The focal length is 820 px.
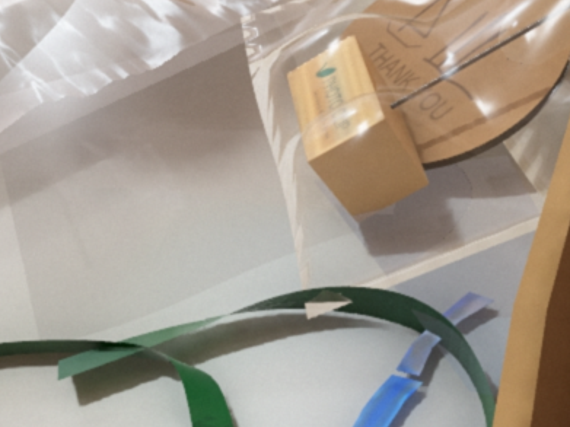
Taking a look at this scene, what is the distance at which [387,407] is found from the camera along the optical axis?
0.175 meters

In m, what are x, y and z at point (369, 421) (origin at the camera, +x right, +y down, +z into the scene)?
(0.018, 0.045, 0.173)

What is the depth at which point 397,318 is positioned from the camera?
19.2 centimetres

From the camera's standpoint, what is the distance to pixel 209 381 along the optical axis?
0.190m

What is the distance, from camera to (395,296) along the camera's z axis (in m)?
0.189

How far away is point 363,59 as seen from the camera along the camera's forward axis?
8.64 inches

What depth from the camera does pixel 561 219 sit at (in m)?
0.079

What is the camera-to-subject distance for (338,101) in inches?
8.39

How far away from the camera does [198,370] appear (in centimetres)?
19.3
